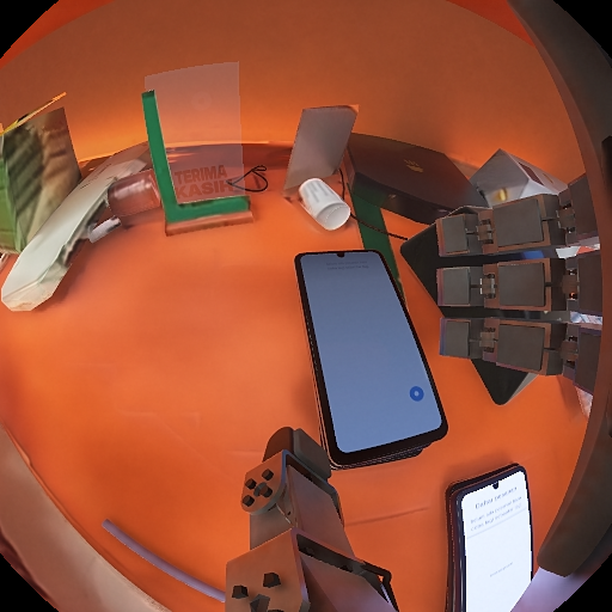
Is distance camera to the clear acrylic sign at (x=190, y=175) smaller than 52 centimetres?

Yes.

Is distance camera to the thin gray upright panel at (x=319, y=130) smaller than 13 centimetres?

No.

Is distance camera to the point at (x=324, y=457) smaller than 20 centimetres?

Yes.

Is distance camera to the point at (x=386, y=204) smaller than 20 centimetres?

No.

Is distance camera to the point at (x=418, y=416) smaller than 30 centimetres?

Yes.

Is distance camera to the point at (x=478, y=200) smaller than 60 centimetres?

Yes.

